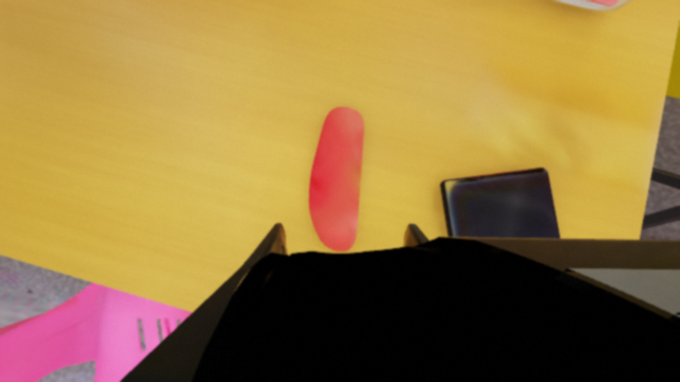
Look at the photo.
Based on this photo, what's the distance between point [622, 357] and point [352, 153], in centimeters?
About 15.1 centimeters.
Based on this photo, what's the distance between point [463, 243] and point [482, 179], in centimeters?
About 16.4 centimeters.
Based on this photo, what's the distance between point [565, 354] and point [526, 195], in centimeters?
About 17.3 centimeters.
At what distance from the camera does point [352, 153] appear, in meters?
About 0.163 meters.
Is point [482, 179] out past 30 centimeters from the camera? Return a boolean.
False
